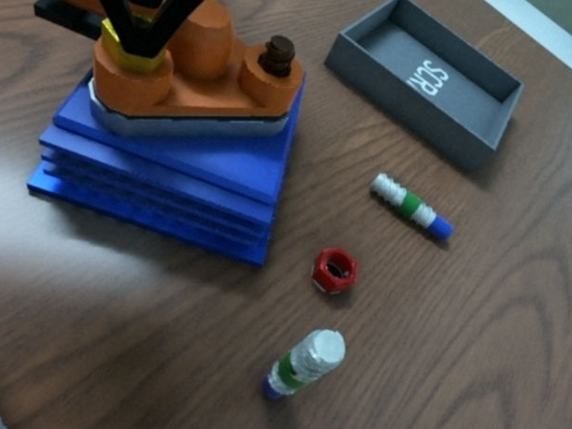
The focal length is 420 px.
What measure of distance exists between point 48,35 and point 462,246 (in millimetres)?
421

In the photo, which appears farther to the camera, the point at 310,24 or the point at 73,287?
the point at 310,24

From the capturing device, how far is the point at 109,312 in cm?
25.9

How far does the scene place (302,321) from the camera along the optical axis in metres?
0.302

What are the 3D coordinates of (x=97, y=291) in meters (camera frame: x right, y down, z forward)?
(-0.118, 0.048, 0.264)

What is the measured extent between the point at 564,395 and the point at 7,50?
54.0cm

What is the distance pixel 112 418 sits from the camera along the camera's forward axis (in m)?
0.229

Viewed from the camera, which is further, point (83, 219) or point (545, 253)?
point (545, 253)

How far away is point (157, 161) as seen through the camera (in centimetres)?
26.7

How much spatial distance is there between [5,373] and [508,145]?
57.5cm

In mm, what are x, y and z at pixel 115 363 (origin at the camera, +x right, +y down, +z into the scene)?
(-99, 87, 244)

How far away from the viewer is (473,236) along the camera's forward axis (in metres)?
0.423

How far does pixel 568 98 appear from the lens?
2.331 feet

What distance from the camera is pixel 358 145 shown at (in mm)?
438

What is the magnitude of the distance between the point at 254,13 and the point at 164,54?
30.0cm

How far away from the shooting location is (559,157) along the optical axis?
1.912 ft

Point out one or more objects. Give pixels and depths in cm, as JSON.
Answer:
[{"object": "stud", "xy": [290, 373], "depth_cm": 22.2}, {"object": "block", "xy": [205, 200], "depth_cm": 26.8}, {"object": "housing", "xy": [217, 61], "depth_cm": 27.3}, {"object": "scrap bin", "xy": [438, 68], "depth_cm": 58.4}, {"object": "locknut", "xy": [340, 259], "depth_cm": 32.9}]

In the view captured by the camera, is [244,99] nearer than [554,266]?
Yes
